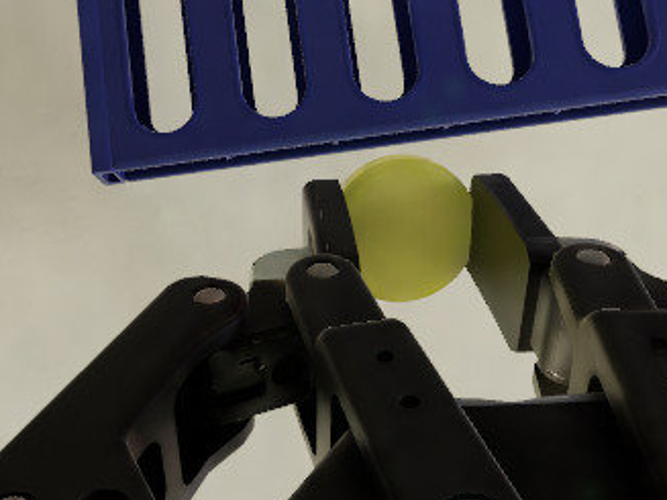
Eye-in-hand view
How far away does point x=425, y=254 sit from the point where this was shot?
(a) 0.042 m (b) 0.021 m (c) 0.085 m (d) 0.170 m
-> d
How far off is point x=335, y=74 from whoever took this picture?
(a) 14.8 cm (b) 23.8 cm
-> b
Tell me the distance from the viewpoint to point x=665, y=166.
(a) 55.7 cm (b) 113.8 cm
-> a
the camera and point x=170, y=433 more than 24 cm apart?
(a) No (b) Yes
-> a
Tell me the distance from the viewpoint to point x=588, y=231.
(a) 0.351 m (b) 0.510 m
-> b
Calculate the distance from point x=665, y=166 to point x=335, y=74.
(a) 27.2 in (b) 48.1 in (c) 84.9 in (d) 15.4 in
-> d
